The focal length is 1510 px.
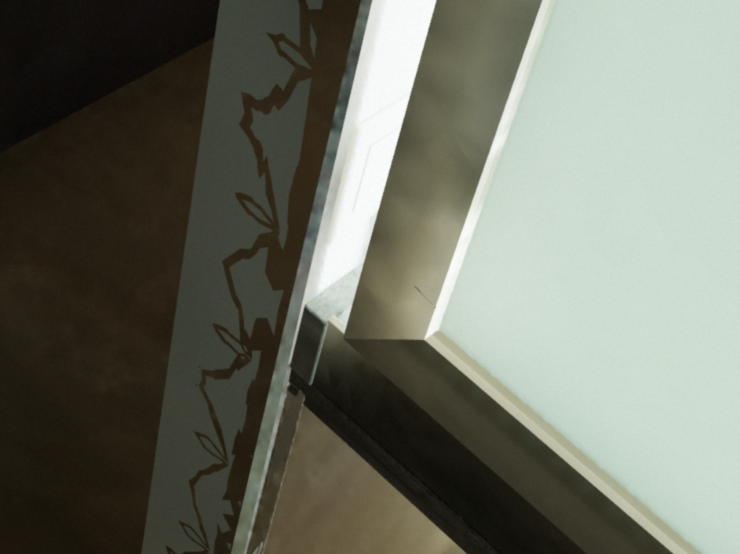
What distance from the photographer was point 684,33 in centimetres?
73.6

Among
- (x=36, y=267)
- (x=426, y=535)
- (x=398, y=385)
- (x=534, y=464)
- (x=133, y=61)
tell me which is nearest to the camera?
(x=534, y=464)

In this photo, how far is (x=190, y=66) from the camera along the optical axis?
255.5 centimetres

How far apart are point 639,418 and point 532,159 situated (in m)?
0.17

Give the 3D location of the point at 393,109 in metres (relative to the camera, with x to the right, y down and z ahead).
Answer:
(0.015, -0.109, 0.983)

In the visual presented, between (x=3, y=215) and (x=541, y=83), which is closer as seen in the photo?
(x=541, y=83)

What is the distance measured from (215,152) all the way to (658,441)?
14.93 inches

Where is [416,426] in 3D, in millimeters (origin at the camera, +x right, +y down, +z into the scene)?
(33, 106, 1071)

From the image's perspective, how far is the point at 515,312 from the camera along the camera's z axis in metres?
0.94

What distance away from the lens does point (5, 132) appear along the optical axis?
233.3cm

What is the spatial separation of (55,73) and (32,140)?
12.1 centimetres

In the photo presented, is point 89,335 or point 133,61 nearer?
point 89,335

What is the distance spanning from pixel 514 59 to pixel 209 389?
537 millimetres

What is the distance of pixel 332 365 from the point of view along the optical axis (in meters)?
1.11

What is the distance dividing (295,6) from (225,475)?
0.52 metres

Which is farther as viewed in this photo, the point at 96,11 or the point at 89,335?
the point at 96,11

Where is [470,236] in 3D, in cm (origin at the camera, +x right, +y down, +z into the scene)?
(6.2, -2.5, 92.8)

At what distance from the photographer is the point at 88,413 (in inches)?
82.16

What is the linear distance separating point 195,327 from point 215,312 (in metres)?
0.04

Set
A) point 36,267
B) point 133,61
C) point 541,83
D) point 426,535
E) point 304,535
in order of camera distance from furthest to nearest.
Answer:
point 133,61, point 36,267, point 426,535, point 304,535, point 541,83

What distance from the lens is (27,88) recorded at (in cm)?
230.3

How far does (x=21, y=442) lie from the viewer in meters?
2.04

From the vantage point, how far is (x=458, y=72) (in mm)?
849
